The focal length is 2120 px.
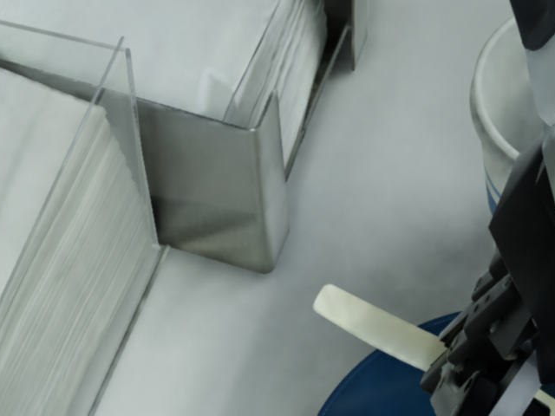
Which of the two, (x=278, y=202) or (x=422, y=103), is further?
(x=422, y=103)

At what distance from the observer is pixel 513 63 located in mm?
857

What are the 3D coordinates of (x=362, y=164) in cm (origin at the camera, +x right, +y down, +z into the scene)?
(3.8, -2.0, 95.3)

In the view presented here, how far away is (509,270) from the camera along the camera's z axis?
647 mm

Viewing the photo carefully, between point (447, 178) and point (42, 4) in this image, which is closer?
point (42, 4)

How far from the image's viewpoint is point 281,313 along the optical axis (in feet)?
2.999

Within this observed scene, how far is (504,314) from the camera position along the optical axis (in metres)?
0.688

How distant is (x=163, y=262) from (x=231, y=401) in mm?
75

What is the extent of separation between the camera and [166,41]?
87.5cm

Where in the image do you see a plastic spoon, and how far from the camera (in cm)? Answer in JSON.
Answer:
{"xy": [364, 315], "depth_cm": 76.8}

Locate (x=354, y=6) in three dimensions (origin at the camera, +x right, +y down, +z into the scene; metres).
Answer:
(0.034, -0.089, 0.936)

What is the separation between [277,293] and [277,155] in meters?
0.074

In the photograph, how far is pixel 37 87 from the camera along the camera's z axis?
2.758 feet

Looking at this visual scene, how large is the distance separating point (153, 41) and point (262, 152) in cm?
7.0

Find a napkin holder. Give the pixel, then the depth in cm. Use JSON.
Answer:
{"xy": [75, 305], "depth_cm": 83.6}

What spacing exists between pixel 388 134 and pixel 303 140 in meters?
0.038

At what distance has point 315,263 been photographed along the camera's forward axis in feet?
3.040

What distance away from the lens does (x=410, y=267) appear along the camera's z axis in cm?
92.4

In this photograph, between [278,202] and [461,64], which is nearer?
[278,202]
